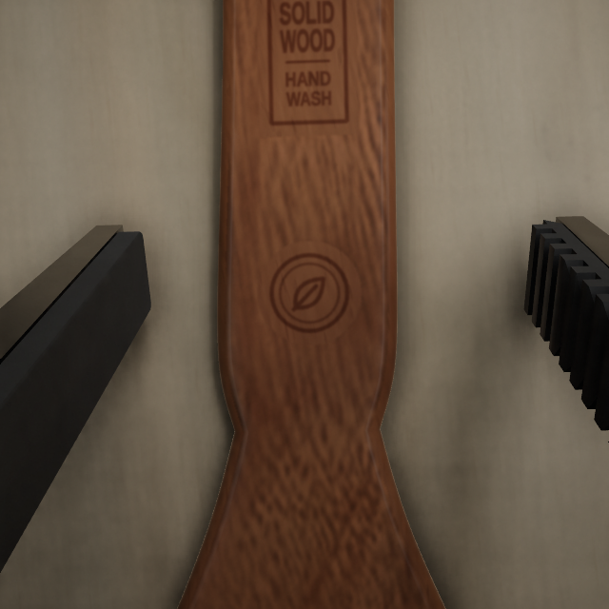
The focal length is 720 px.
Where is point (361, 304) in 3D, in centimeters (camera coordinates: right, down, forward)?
(0.8, 0.0, 10.1)

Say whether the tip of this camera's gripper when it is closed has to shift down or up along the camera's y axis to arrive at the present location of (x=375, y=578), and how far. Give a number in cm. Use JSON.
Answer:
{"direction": "down", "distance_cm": 4.4}

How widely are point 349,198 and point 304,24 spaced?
2.6 cm

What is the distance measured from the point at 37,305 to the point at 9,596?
2.41 inches

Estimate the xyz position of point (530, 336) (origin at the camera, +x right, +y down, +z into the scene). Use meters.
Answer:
(0.034, 0.005, 0.109)

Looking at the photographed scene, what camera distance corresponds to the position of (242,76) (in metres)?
0.102

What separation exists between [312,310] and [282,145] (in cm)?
2.4

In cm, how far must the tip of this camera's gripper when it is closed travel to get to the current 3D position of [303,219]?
0.9

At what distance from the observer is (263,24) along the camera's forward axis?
10.2 cm

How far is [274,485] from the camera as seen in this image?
0.102m

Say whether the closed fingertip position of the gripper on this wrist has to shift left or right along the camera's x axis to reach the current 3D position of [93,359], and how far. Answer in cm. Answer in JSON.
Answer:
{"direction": "left", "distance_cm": 2.7}

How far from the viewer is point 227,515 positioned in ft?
0.335

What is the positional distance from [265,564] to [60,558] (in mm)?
33

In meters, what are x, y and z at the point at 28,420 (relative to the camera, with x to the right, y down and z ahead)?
(-0.023, 0.010, 0.060)

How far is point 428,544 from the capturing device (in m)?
0.108

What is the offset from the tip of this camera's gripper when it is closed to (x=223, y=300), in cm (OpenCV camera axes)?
(-1.6, 0.5, 0.4)

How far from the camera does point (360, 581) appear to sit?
0.101m

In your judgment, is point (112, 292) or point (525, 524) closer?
point (112, 292)

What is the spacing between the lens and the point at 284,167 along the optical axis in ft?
0.333

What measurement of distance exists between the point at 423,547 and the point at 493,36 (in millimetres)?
79

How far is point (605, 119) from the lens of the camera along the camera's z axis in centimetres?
11.1

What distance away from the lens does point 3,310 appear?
0.234ft

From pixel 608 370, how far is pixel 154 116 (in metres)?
0.077
